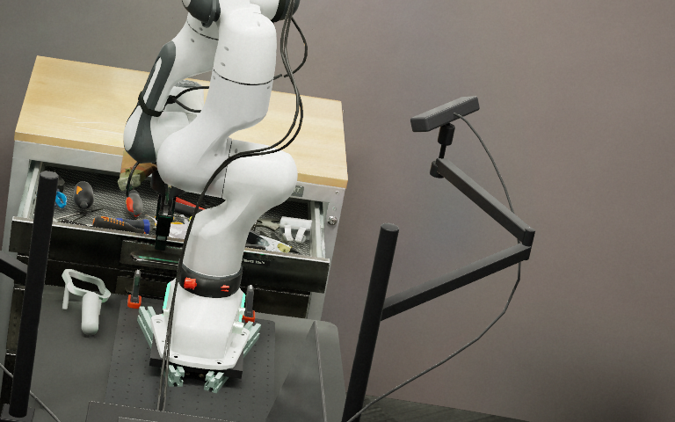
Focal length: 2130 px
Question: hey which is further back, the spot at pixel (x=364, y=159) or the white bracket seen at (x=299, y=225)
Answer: the spot at pixel (x=364, y=159)

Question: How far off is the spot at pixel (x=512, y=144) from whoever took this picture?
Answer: 5.21 metres

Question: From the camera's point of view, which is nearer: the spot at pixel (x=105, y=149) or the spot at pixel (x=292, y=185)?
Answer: the spot at pixel (x=292, y=185)

